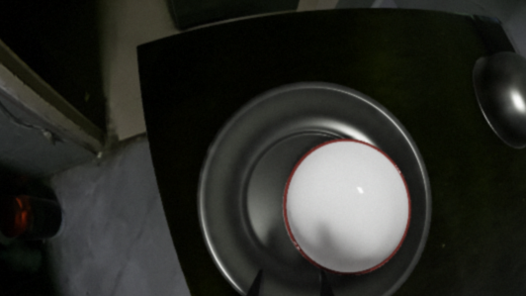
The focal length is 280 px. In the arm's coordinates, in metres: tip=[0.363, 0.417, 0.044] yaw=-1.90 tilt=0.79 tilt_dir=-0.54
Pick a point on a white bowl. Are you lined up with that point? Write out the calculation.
White bowl: pixel (364, 189)
Spot straight below the gripper: (274, 255)
Error right in the picture ≈ 0.064 m
Error up in the picture ≈ 0.047 m
Picture right, in the arm's axes = (cos(yaw), sin(yaw)) = (cos(-1.90), sin(-1.90)) = (-0.323, -0.946)
Picture up, in the arm's axes = (-sin(yaw), cos(yaw)) = (0.946, -0.323)
Move = error right × picture right + error up × picture up = 0.064 × (-0.323, -0.946) + 0.047 × (0.946, -0.323) = (0.024, -0.076) m
Goal = tip + move = (0.363, 0.417) + (0.024, -0.076) = (0.387, 0.341) m
Distance to move = √(0.024² + (-0.076)²) = 0.080 m
Lined up (within 0.02 m)? 0.080 ≥ 0.02, so no
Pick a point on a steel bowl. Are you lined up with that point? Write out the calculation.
Steel bowl: pixel (520, 106)
Spot straight below the gripper: (274, 255)
Error right in the picture ≈ 0.246 m
Error up in the picture ≈ 0.136 m
Picture right, in the arm's axes = (cos(yaw), sin(yaw)) = (cos(-1.90), sin(-1.90)) = (-0.323, -0.946)
Picture up, in the arm's axes = (-sin(yaw), cos(yaw)) = (0.946, -0.323)
Move = error right × picture right + error up × picture up = 0.246 × (-0.323, -0.946) + 0.136 × (0.946, -0.323) = (0.049, -0.277) m
Goal = tip + move = (0.363, 0.417) + (0.049, -0.277) = (0.412, 0.140) m
Distance to move = √(0.049² + (-0.277)²) = 0.281 m
Lined up (within 0.02 m)? 0.281 ≥ 0.02, so no
